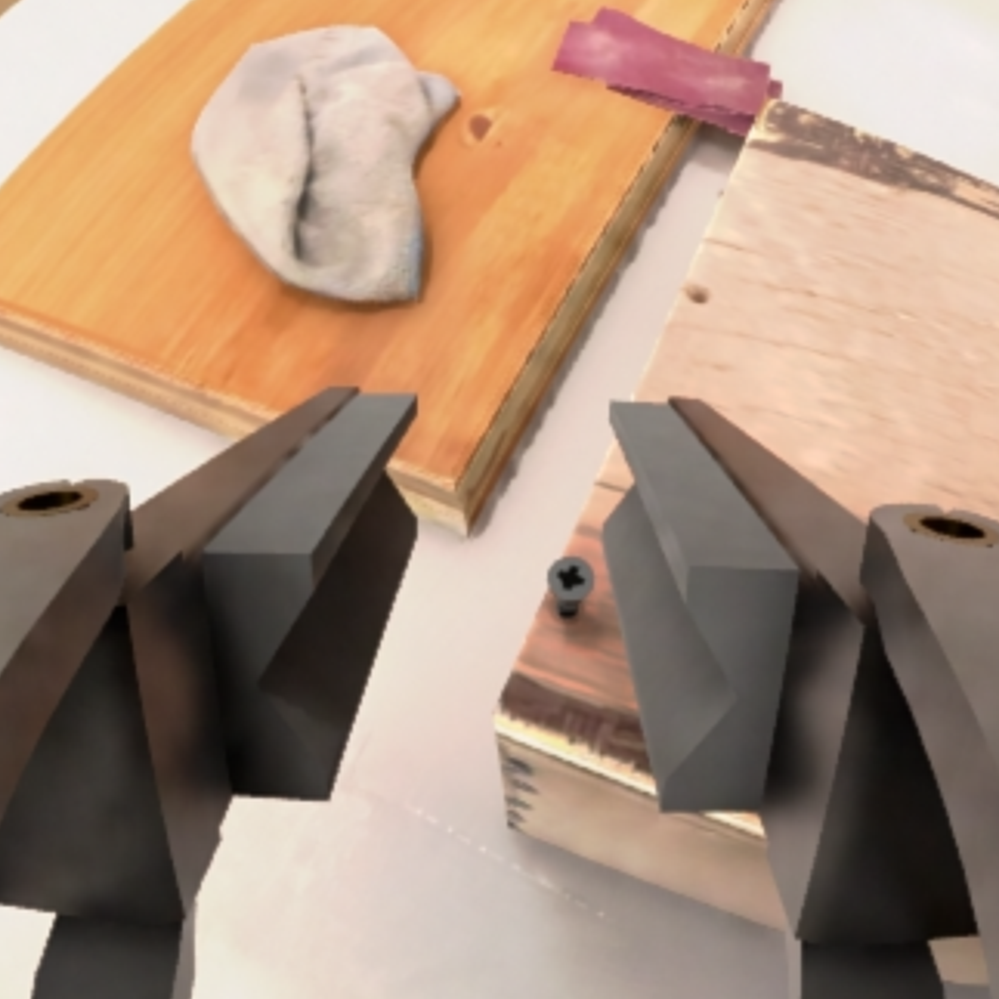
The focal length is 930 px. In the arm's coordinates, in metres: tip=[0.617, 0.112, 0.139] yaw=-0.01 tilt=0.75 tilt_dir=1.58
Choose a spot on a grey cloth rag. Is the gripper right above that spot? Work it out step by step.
Grey cloth rag: at (301, 177)
Spot straight below the gripper: (517, 757)
Gap right in the picture ~ -0.091 m
Gap up in the picture ~ 0.215 m
Picture right, in the arm's axes = (cos(yaw), sin(yaw)) = (cos(-0.01), sin(-0.01)) = (1.000, -0.010)
Picture up, in the arm's axes = (-sin(yaw), cos(yaw)) = (0.010, 1.000)
Move = gap right * picture right + gap up * picture up = -0.091 * (1.000, -0.010) + 0.215 * (0.010, 1.000) = (-0.089, 0.216) m
New position = tip + move = (0.617, 0.112) + (-0.089, 0.216) = (0.528, 0.328) m
Length of the move = sqrt((-0.089)**2 + 0.216**2) = 0.234 m
Lined up (within 0.02 m)? 0.234 >= 0.02, so no
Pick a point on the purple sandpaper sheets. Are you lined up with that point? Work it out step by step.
Purple sandpaper sheets: at (654, 72)
Spot straight below the gripper: (517, 757)
Gap right in the picture ~ 0.053 m
Gap up in the picture ~ 0.301 m
Picture right, in the arm's axes = (cos(yaw), sin(yaw)) = (cos(-0.01), sin(-0.01)) = (1.000, -0.010)
Picture up, in the arm's axes = (-sin(yaw), cos(yaw)) = (0.010, 1.000)
Move = gap right * picture right + gap up * picture up = 0.053 * (1.000, -0.010) + 0.301 * (0.010, 1.000) = (0.056, 0.300) m
New position = tip + move = (0.617, 0.112) + (0.056, 0.300) = (0.673, 0.412) m
Length of the move = sqrt(0.056**2 + 0.300**2) = 0.305 m
Lined up (within 0.02 m)? 0.305 >= 0.02, so no
